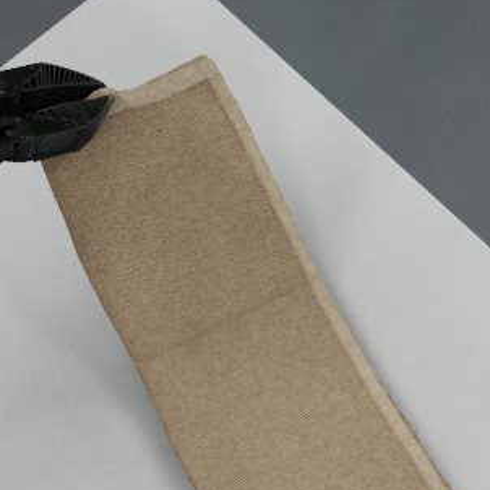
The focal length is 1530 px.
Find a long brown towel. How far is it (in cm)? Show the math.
Pixel: (275, 404)
Edge pixels: (173, 450), (358, 344)
Size in pixels = sqrt((358 - 173)^2 + (450 - 344)^2) = 213 px
Physical size: about 16.2 cm
Distance from the camera = focal length * physical size / size in pixels = 1530 * 16.2 / 213 = 116.4 cm
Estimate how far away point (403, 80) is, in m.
2.236
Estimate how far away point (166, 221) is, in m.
1.175
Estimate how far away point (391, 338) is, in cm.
118.1
